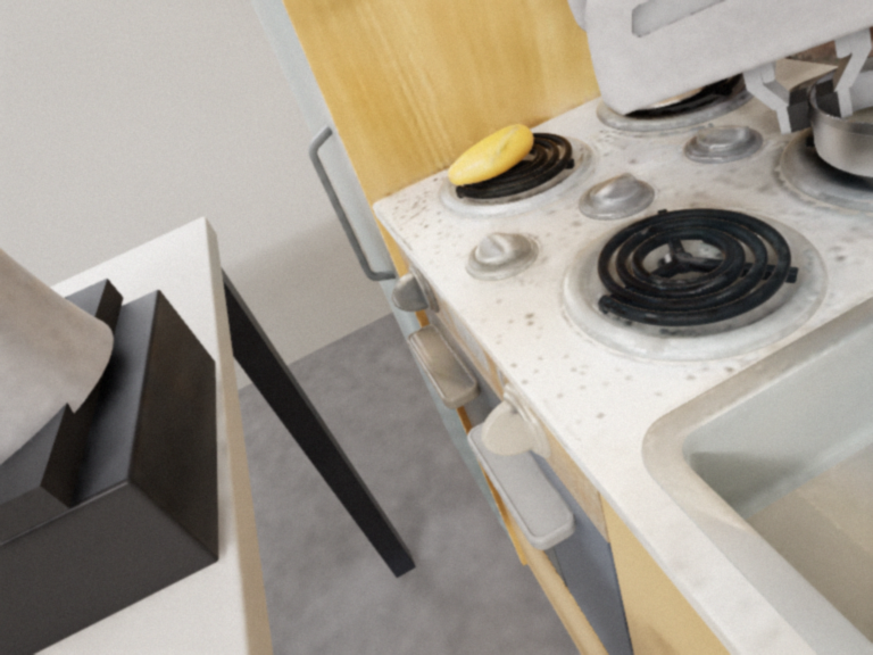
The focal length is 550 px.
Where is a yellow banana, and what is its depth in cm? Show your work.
Pixel: (513, 141)
Opposite edges: (449, 177), (533, 135)
Size in the image = √((533 − 449)² + (177 − 135)²) = 94 px
Physical size ≈ 7.5 cm
Depth = focal length × physical size / size in the image = 550 × 7.5 / 94 = 43.9 cm
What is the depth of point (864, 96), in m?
0.323
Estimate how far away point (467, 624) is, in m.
0.908
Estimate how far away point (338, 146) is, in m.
0.525
